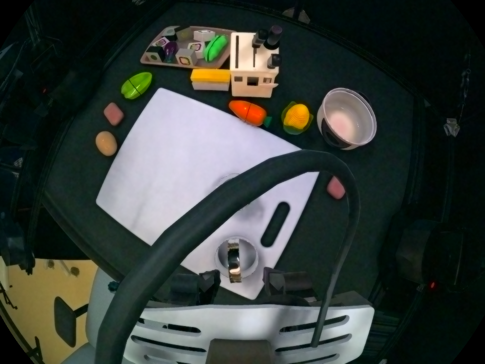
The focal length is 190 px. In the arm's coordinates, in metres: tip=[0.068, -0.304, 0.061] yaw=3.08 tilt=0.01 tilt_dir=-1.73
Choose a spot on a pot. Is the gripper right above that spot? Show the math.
Pot: pixel (336, 123)
Going straight down, the gripper lands at: (242, 252)
Error right in the image ≈ 0.190 m
Error up in the image ≈ 0.232 m
Image right, in the arm's axes = (cos(yaw), sin(yaw)) = (cos(3.08), sin(3.08)) = (-0.998, 0.062)
Image up, in the arm's axes = (-sin(yaw), cos(yaw)) = (-0.062, -0.998)
Move = error right × image right + error up × image up = 0.190 × (-0.998, 0.062) + 0.232 × (-0.062, -0.998) = (-0.204, -0.220) m
Target = tip + move = (0.068, -0.304) + (-0.204, -0.220) = (-0.136, -0.524) m
Length of the move = √((-0.204)² + (-0.220)²) = 0.300 m
Lined up (within 0.02 m)? 0.300 ≥ 0.02, so no
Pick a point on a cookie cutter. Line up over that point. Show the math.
Cookie cutter: pixel (232, 258)
Going straight down, the gripper lands at: (242, 252)
Error right in the image ≈ -0.011 m
Error up in the image ≈ 0.009 m (measured in the arm's xy plane; from this camera angle, the point appears below the landing spot)
Image right, in the arm's axes = (cos(yaw), sin(yaw)) = (cos(3.08), sin(3.08)) = (-0.998, 0.062)
Image up, in the arm's axes = (-sin(yaw), cos(yaw)) = (-0.062, -0.998)
Move = error right × image right + error up × image up = -0.011 × (-0.998, 0.062) + 0.009 × (-0.062, -0.998) = (0.010, -0.010) m
Target = tip + move = (0.068, -0.304) + (0.010, -0.010) = (0.078, -0.314) m
Length of the move = √(0.010² + (-0.010)²) = 0.014 m
Lined up before the move (within 0.02 m)? 0.014 < 0.02, so yes
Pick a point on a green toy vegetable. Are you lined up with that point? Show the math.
Green toy vegetable: pixel (129, 92)
Going straight down, the gripper lands at: (242, 252)
Error right in the image ≈ -0.235 m
Error up in the image ≈ 0.304 m
Image right, in the arm's axes = (cos(yaw), sin(yaw)) = (cos(3.08), sin(3.08)) = (-0.998, 0.062)
Image up, in the arm's axes = (-sin(yaw), cos(yaw)) = (-0.062, -0.998)
Move = error right × image right + error up × image up = -0.235 × (-0.998, 0.062) + 0.304 × (-0.062, -0.998) = (0.216, -0.318) m
Target = tip + move = (0.068, -0.304) + (0.216, -0.318) = (0.284, -0.622) m
Length of the move = √(0.216² + (-0.318)²) = 0.384 m
Lined up (within 0.02 m)? 0.384 ≥ 0.02, so no
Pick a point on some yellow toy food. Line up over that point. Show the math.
Yellow toy food: pixel (294, 116)
Going straight down, the gripper lands at: (242, 252)
Error right in the image ≈ 0.080 m
Error up in the image ≈ 0.206 m
Image right, in the arm's axes = (cos(yaw), sin(yaw)) = (cos(3.08), sin(3.08)) = (-0.998, 0.062)
Image up, in the arm's axes = (-sin(yaw), cos(yaw)) = (-0.062, -0.998)
Move = error right × image right + error up × image up = 0.080 × (-0.998, 0.062) + 0.206 × (-0.062, -0.998) = (-0.093, -0.201) m
Target = tip + move = (0.068, -0.304) + (-0.093, -0.201) = (-0.025, -0.505) m
Length of the move = √((-0.093)² + (-0.201)²) = 0.221 m
Lined up before the move (within 0.02 m)? 0.221 ≥ 0.02, so no
